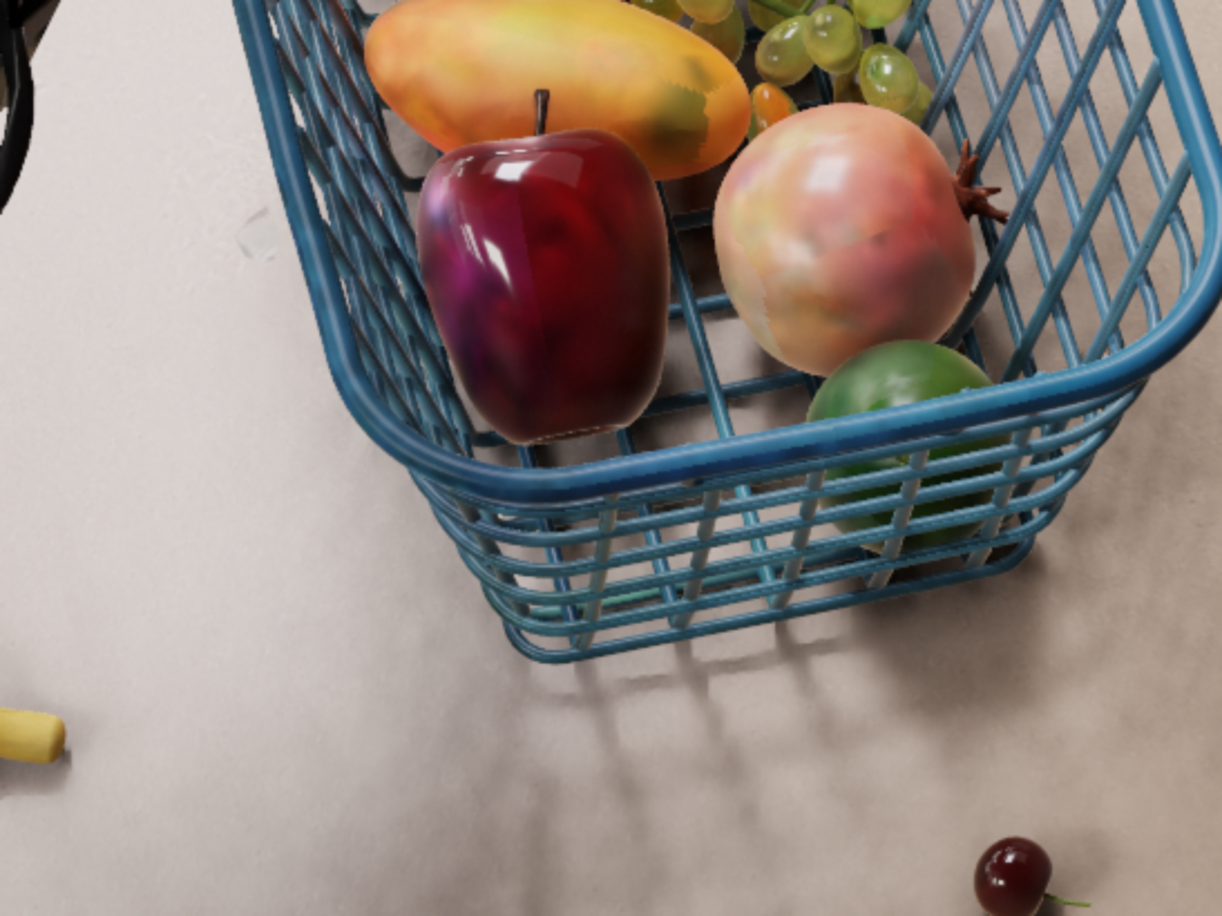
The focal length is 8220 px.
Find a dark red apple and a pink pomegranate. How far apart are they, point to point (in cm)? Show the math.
Dark red apple: at (559, 331), depth: about 226.9 cm
Pink pomegranate: at (823, 233), depth: about 227.6 cm
Gap in the image plane: about 7.7 cm
Depth gap = 227.6 - 226.9 = 0.7 cm
Total distance = sqrt(gap in the image plane^2 + depth gap^2) = sqrt(7.7^2 + 0.7^2) = 7.7 cm
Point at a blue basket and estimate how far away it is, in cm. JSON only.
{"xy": [318, 72], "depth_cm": 224.4}
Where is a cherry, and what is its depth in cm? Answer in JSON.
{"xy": [1013, 885], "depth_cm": 221.4}
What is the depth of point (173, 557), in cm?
228.9
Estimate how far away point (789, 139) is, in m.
2.294
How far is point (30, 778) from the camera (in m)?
2.244
